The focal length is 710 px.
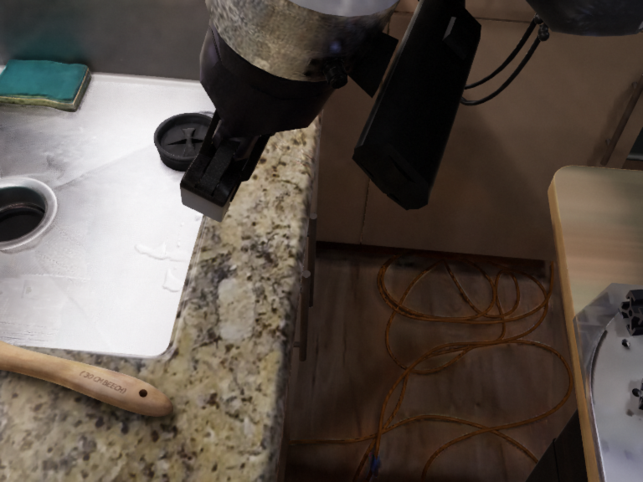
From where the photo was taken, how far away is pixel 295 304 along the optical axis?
1.939 feet

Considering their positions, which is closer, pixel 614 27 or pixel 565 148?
pixel 614 27

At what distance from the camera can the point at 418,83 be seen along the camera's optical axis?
0.354m

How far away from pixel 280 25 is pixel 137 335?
50.4cm

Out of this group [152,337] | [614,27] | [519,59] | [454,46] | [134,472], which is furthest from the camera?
[519,59]

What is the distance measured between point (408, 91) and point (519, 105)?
962mm

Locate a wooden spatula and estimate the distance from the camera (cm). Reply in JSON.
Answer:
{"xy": [15, 361], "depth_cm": 52.0}

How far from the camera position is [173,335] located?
0.562 metres

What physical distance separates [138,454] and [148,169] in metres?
0.470

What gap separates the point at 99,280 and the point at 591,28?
615 mm

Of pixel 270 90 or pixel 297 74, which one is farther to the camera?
pixel 270 90

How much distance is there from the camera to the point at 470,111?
49.74 inches

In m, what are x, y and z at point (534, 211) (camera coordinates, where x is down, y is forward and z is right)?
(-0.061, 1.448, 0.438)

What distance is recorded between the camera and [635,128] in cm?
126.5

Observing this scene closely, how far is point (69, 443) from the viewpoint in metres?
0.502

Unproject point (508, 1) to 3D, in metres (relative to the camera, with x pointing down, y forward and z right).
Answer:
(-0.372, 1.093, 0.290)

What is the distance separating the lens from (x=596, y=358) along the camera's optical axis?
504 millimetres

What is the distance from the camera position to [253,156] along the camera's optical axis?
422 millimetres
